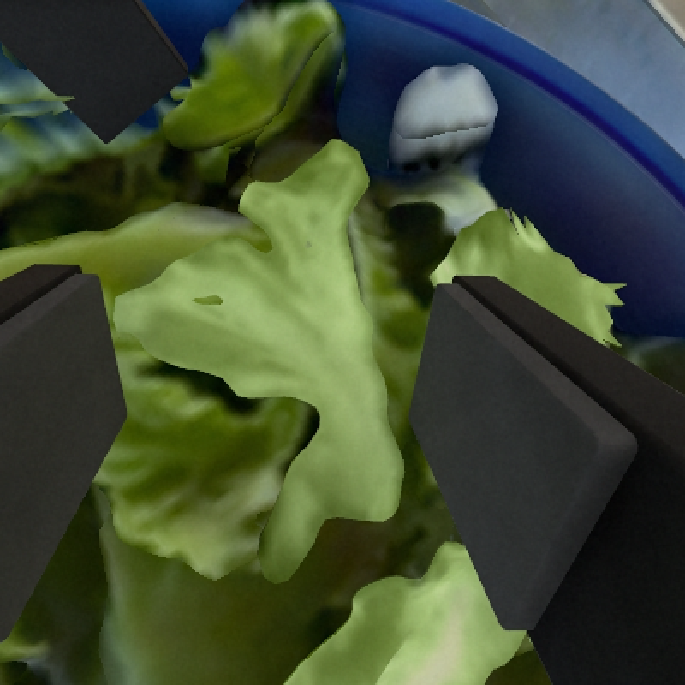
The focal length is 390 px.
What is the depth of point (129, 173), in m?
0.120
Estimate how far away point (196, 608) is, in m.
0.076
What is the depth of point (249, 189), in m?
0.082
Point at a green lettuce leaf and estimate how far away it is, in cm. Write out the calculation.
Position in the image: (269, 300)
Opposite edges: (235, 238), (397, 506)
Apparent size = √((397 − 235)² + (506 − 238)²) = 313 px
Actual size ≈ 6.0 cm
Distance from the camera = focal length × actual size / apparent size = 390 × 6.0 / 313 = 7.5 cm
